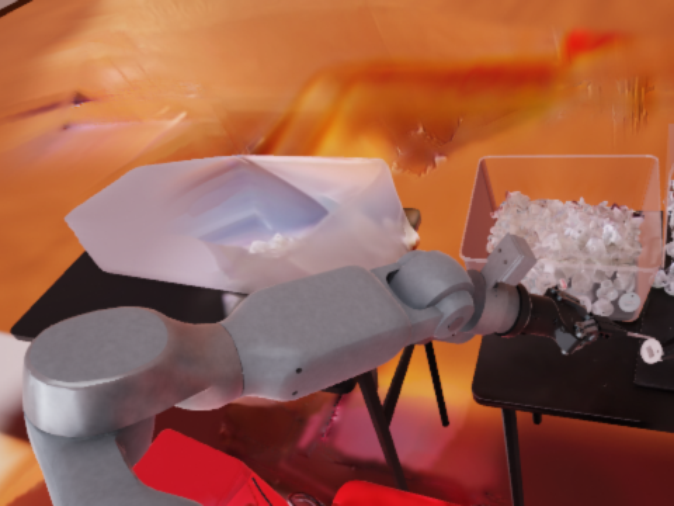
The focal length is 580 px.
I'd like the distance from the camera to pixel (159, 345).
Answer:
0.449 m.
I'd like the distance from the camera to pixel (521, 196).
Answer:
1.091 m.
I'd like the distance from the camera to pixel (362, 218).
Answer:
1.165 m.
I'd like the distance from the camera to pixel (195, 347).
Answer:
0.477 m.
I'd like the distance from the camera to pixel (120, 492).
Answer:
0.390 m.
I'd like the distance from the camera to pixel (461, 329).
Answer:
0.675 m.
